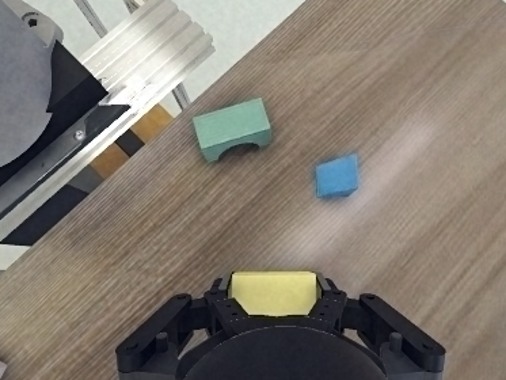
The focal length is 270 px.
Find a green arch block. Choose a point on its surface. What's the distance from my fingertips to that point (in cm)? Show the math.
Where the fingertips would meet: pixel (273, 285), depth ≈ 21.0 cm
Green arch block: pixel (223, 135), depth ≈ 22.3 cm
Ahead = object depth − fingertip depth = 22.3 − 21.0 = 1.3 cm
Right of the fingertips ≈ -4.0 cm
Down from the fingertips ≈ -12.0 cm
Straight-line distance = √(ahead² + right² + down²) = √(1.3² + (-4.0)² + (-12.0)²) = 12.7 cm
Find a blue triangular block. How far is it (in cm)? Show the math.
Position in the image: (345, 170)
Opposite edges: (336, 160), (337, 196)
Apparent size = √((337 − 336)² + (196 − 160)²) = 36 px
True size ≈ 3.1 cm
Distance from the camera = focal length × true size / apparent size = 270 × 3.1 / 36 = 23.2 cm
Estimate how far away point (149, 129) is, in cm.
83.9
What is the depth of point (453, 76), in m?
0.264
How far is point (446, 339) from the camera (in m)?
0.229
